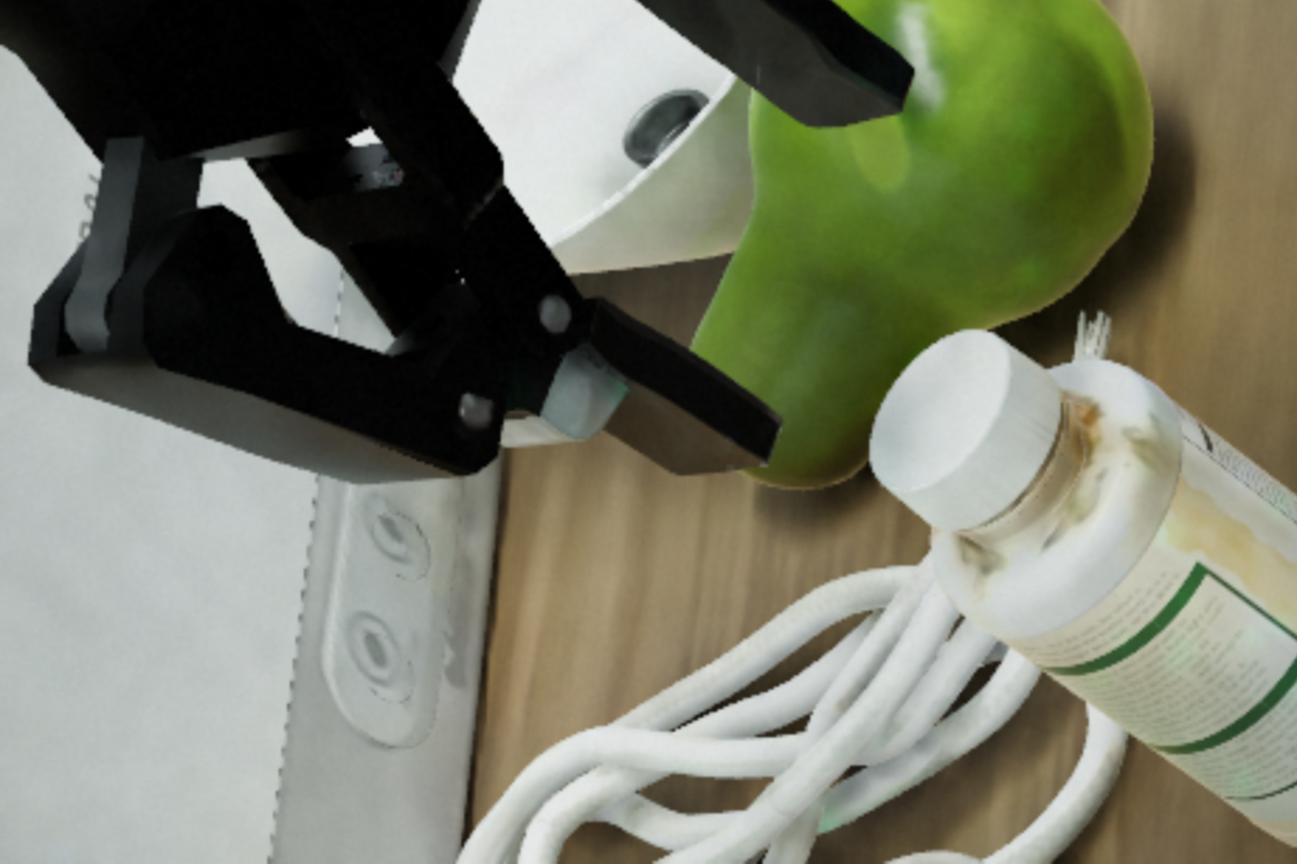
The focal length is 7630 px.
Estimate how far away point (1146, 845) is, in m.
1.146
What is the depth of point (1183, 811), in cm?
114.4
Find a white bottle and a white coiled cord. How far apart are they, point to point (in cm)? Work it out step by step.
White bottle: at (1090, 558), depth: about 106.7 cm
White coiled cord: at (859, 696), depth: about 117.9 cm
Difference in the image plane: about 4.4 cm
Depth difference = 117.9 - 106.7 = 11.2 cm
Total distance = sqrt(difference in the image plane^2 + depth difference^2) = sqrt(4.4^2 + 11.2^2) = 12.0 cm
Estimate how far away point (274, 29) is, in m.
0.981
